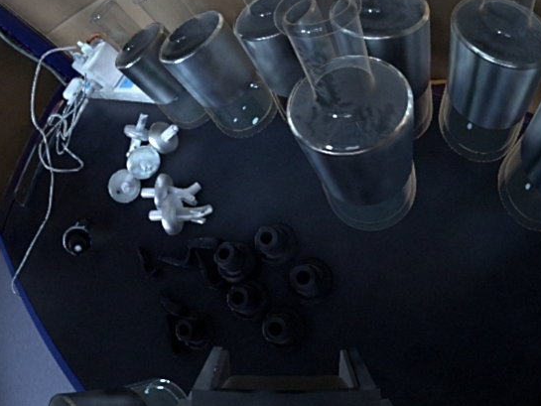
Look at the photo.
Between the spot at column 76, row 354 and the rubber stopper at column 201, row 328, the closer to the fingers is the rubber stopper at column 201, row 328.
